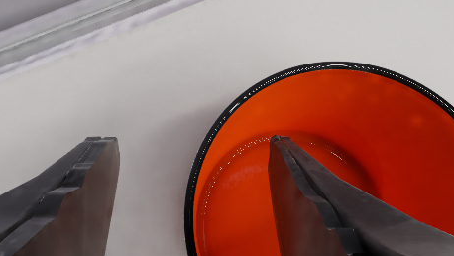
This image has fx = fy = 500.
**How far is it from the fingertips to pixel [445, 94]? I need it in mm.**
149 mm

